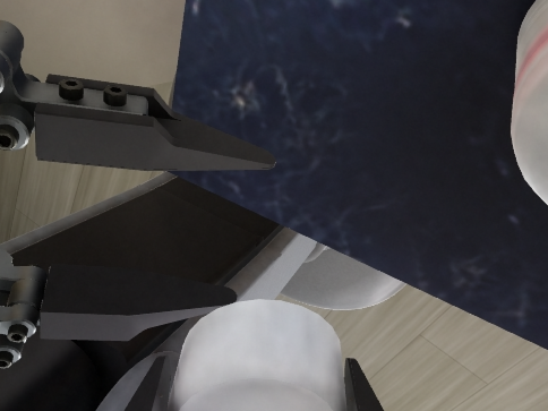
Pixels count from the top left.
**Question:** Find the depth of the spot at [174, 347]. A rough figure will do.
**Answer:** 44 cm

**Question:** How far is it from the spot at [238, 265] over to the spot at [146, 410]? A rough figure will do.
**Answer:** 51 cm

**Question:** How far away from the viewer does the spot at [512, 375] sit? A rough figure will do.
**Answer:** 126 cm

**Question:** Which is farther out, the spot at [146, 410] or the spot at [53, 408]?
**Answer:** The spot at [53, 408]

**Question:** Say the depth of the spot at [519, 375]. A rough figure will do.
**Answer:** 126 cm

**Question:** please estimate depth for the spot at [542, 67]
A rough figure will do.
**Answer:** 17 cm

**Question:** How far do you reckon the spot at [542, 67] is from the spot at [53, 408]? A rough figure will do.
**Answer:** 37 cm

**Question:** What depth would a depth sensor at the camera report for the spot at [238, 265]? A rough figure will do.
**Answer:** 59 cm

